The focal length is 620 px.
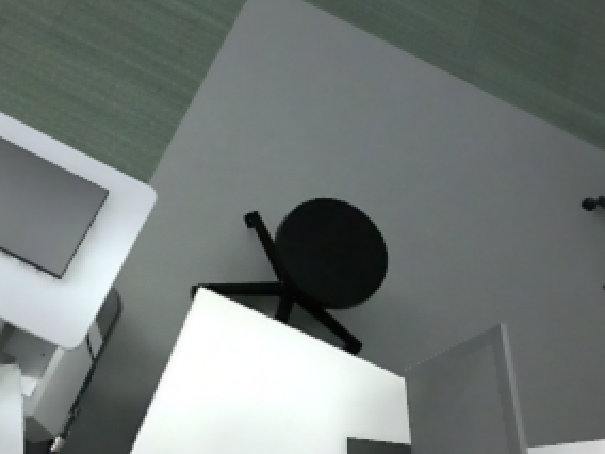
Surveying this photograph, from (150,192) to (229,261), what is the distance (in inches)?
36.35

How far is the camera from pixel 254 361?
1365mm

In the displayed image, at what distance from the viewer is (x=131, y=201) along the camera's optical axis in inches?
52.73

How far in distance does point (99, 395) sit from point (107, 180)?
0.883 m

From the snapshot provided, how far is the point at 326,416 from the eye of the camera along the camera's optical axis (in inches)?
54.19

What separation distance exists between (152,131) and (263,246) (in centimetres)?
63.4

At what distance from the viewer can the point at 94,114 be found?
2309mm

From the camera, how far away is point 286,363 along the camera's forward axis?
1391 millimetres

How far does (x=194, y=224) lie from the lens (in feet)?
7.453

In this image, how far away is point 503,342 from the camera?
115.8 centimetres

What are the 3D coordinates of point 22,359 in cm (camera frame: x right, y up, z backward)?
(-60.7, -28.5, -123.9)

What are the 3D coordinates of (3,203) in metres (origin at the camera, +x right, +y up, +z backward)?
(-0.625, 0.053, -1.207)

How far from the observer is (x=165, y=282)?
7.008ft
